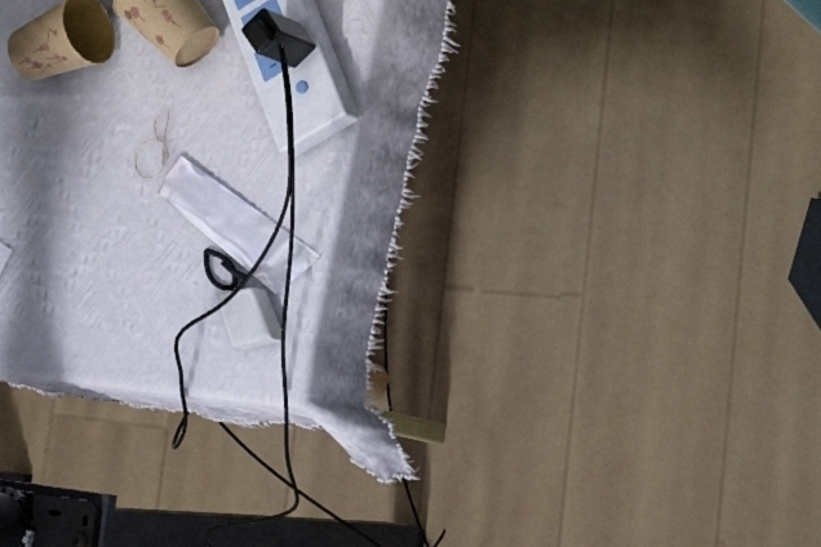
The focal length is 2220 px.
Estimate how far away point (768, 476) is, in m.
2.472
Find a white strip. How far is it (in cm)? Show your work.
Position in the image: (183, 178)
Edge pixels: (201, 230), (229, 191)
Size in the image = √((229 − 201)² + (230 − 191)²) = 48 px
Actual size ≈ 4.6 cm
Distance from the camera = focal length × actual size / size in the image = 2220 × 4.6 / 48 = 212.8 cm
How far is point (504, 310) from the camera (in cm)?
267.6
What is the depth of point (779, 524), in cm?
245.5
